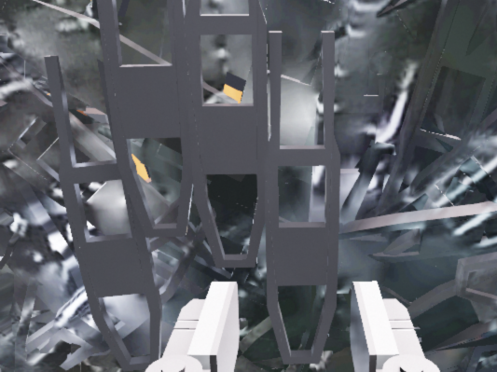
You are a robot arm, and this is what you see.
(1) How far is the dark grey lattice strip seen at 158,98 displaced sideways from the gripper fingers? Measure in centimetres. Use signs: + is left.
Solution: +3.7
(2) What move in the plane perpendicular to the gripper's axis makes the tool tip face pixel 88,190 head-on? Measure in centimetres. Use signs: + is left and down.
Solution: +6.8, -2.5
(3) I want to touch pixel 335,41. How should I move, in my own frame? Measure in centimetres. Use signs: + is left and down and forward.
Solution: -1.2, -7.4, +2.7
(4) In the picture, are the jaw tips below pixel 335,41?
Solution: yes
